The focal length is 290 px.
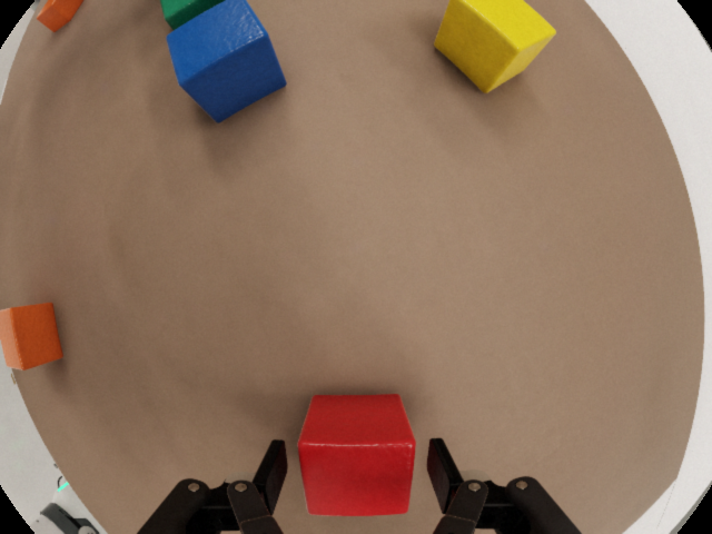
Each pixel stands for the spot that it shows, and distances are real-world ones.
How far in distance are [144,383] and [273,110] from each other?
0.643ft

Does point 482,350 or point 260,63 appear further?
point 482,350

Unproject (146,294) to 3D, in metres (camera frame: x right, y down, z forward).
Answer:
(-0.132, 0.017, 0.147)

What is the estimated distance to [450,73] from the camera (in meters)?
0.15

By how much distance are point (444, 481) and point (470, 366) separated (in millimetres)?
70

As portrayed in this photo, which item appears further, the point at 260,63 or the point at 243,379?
the point at 243,379

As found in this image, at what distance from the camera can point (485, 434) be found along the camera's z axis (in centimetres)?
14.9

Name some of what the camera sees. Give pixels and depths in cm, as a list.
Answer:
- blue block (230, 45): 9.7 cm
- orange block (35, 318): 12.3 cm
- yellow block (500, 55): 11.0 cm
- red block (364, 472): 10.0 cm

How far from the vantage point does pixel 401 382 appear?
0.487 ft

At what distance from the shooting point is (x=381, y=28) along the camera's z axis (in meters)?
0.15

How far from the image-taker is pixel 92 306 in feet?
0.48

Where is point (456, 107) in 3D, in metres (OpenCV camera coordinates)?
(0.060, -0.095, 0.147)

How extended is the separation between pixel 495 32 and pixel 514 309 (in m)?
0.15

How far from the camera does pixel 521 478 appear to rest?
0.08 m

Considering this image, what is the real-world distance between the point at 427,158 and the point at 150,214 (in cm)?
17.0

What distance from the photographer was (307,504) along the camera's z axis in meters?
0.10

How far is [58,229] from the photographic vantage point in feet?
0.48
